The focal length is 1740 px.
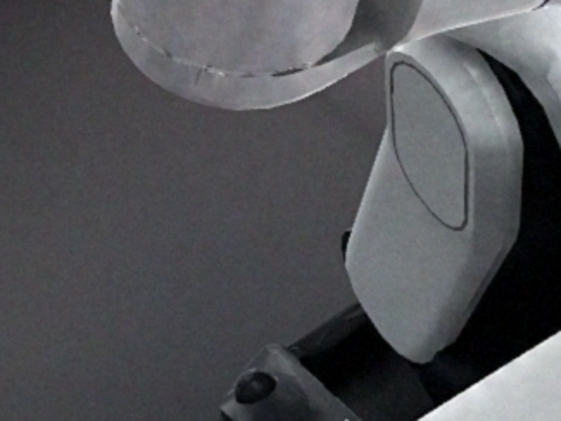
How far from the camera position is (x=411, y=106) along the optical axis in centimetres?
123.4

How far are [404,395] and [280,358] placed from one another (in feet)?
0.523

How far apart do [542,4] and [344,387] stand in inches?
46.13

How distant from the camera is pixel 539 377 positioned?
1.030 metres

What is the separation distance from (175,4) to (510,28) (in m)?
0.471

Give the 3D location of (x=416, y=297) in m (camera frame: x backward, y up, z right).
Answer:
(-1.459, -0.073, 0.115)

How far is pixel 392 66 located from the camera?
1226mm

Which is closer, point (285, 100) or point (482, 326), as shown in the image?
point (285, 100)

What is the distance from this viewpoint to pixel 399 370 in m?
1.871

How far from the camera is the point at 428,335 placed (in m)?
1.491

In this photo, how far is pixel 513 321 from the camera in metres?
1.550

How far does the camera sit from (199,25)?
0.675m

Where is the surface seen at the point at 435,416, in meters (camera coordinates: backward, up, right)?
(-1.030, -0.123, 0.093)

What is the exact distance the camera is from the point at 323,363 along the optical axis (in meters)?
1.861

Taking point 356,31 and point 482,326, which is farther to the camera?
point 482,326

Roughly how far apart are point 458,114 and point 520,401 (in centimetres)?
23.4

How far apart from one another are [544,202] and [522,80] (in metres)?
0.401

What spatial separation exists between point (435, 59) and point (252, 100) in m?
0.490

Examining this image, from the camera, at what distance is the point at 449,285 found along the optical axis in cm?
137.4

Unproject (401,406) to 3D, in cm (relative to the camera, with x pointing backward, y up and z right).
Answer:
(-182.4, -20.7, 12.7)
